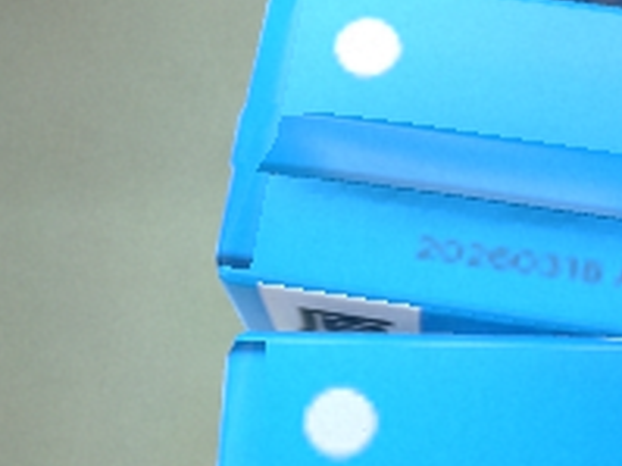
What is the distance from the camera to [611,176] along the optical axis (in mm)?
153

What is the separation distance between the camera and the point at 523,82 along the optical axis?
0.159 meters

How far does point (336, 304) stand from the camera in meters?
0.156

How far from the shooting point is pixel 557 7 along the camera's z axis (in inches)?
6.36

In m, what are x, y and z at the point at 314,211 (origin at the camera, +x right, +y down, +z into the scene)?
(0.000, -0.002, 0.157)

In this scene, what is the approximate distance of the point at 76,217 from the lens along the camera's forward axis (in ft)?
0.896

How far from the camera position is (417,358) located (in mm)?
149

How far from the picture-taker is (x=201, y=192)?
27.2 centimetres

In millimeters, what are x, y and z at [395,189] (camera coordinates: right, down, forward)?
(9, -5, 157)

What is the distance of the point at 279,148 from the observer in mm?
159

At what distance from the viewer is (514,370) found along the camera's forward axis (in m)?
0.148
